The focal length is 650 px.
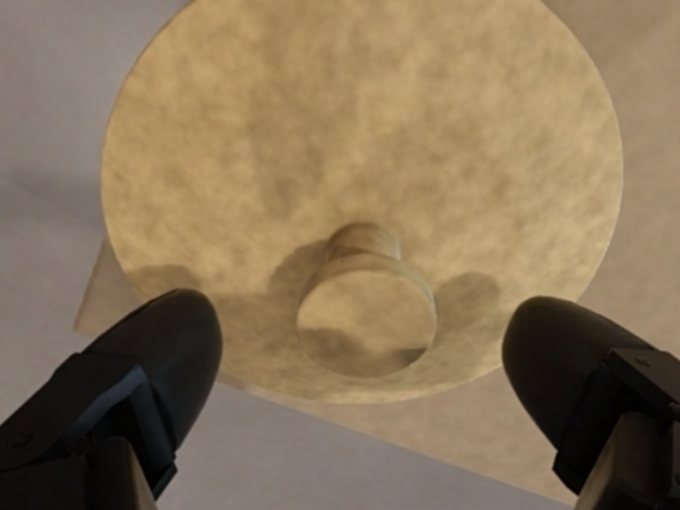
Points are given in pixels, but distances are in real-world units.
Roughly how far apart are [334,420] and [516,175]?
0.779 ft

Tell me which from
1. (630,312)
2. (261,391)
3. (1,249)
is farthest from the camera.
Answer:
(1,249)

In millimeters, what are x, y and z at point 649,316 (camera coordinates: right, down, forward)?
(151, 30, 317)

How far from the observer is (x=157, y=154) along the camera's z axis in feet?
0.51

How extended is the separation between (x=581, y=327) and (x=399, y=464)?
1.45 m

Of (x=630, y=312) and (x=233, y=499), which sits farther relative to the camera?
(x=233, y=499)

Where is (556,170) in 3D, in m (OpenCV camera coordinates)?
(0.051, -0.020, 0.155)

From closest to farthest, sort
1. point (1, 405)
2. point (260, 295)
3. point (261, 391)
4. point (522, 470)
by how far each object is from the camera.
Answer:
point (260, 295)
point (261, 391)
point (522, 470)
point (1, 405)

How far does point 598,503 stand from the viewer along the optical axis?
0.08 m

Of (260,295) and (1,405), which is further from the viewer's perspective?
(1,405)

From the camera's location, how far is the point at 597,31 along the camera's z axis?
24.1cm

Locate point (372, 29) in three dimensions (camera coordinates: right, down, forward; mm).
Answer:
(7, -47, 138)

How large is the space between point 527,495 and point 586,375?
1604 millimetres

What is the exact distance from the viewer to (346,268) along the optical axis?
130mm

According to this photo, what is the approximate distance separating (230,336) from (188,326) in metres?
0.06

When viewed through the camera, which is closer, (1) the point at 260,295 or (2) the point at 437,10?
(2) the point at 437,10

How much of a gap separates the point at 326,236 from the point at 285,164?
0.067 ft

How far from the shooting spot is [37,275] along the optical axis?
3.899ft

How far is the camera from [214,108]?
0.479 ft

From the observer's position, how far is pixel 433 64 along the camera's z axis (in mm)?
140

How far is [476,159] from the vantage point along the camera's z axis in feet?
0.49

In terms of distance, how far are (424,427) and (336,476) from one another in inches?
48.39

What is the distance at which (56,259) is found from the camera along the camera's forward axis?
3.834ft
